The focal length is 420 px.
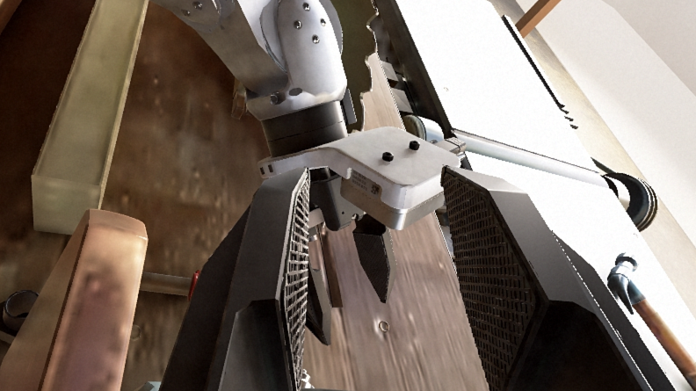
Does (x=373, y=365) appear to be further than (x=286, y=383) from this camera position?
Yes

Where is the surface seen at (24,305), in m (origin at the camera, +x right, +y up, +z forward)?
(-0.168, -0.057, 0.210)

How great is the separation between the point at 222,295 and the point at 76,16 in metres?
0.396

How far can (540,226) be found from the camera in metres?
0.067

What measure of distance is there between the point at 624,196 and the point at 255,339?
0.980 meters

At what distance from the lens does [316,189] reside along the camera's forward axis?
22.8cm

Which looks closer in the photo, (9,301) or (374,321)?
(9,301)

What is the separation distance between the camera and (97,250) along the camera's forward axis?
9.8cm

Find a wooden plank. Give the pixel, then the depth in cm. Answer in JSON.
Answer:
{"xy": [90, 98], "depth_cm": 24.4}

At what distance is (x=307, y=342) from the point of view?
0.965 feet

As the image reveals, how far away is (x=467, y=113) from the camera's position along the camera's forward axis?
0.676 meters

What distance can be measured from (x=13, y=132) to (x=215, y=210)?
140 mm

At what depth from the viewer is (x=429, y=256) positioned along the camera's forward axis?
41.1 centimetres

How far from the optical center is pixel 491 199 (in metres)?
0.073

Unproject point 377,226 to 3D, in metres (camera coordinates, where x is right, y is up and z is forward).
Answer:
(0.020, -0.021, 0.281)

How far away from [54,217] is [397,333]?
255mm

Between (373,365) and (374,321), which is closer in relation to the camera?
(373,365)

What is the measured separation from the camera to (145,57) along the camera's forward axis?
36.3 cm
